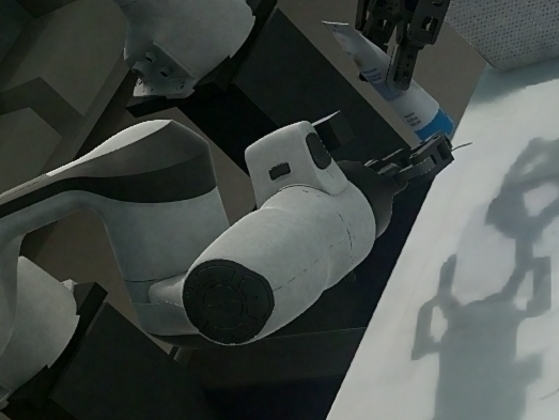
point (361, 319) depth from viewpoint ... 7.1 feet
point (549, 332) z-depth ... 4.4 feet
Distance (point (361, 224), point (549, 332)) ... 0.6 feet
point (345, 326) distance to camera ... 7.1 feet
point (186, 167) z-depth ... 4.1 feet
point (157, 18) camera range ... 7.0 feet
point (433, 148) camera depth ... 4.6 feet
point (361, 319) → point (157, 18) length ... 1.6 feet
